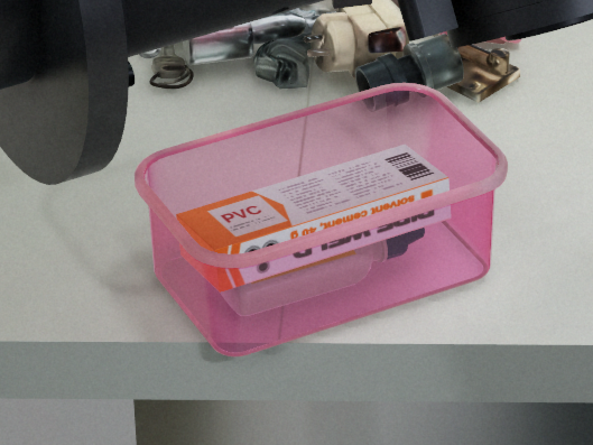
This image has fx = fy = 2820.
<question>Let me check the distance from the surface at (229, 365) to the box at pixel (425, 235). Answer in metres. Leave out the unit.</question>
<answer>0.13</answer>
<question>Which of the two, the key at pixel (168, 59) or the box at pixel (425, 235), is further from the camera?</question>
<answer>key</answer>
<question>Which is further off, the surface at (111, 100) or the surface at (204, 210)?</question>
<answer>surface at (204, 210)</answer>
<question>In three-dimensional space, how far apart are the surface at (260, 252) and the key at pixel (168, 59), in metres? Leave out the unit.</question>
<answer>0.32</answer>
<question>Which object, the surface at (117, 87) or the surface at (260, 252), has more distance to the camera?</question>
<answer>surface at (260, 252)</answer>
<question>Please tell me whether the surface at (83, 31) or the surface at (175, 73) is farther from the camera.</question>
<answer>surface at (175, 73)</answer>
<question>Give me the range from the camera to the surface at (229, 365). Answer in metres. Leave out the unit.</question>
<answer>1.54</answer>
